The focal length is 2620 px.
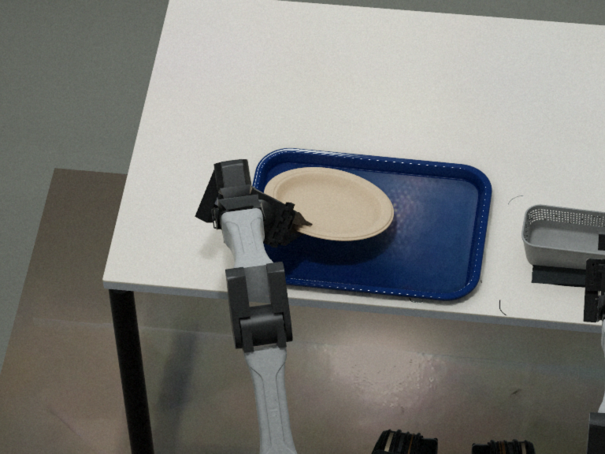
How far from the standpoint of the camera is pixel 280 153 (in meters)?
4.65

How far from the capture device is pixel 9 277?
17.967 feet

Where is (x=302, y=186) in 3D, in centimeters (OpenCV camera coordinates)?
(-0.1, -7.1, 457.5)

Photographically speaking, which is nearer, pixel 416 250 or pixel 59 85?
pixel 416 250

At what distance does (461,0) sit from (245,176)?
176.1 cm

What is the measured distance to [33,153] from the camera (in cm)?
569.6

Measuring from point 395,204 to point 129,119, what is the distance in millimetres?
1297

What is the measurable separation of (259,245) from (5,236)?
1544 mm

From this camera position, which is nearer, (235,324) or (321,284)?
(235,324)

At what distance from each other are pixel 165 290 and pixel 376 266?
0.36 meters

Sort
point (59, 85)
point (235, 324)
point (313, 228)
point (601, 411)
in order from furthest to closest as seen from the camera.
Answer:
point (59, 85) → point (313, 228) → point (235, 324) → point (601, 411)

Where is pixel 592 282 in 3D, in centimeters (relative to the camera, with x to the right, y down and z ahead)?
(45.0, 8.6, 408.1)

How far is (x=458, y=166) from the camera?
15.159ft

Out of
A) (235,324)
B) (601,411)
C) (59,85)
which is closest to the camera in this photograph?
(601,411)

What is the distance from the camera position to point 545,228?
4543mm

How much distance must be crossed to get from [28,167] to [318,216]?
132.5 centimetres

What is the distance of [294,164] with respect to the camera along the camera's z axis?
4658 mm

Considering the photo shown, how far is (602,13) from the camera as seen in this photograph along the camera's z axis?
5.92 m

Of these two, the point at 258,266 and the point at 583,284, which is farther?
the point at 583,284

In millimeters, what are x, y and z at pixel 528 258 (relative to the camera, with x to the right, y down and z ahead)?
(386, 55, 4489)

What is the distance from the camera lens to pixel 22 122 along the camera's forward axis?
5755 millimetres

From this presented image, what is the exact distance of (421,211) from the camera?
4577 millimetres

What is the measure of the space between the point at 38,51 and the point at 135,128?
1.079 feet
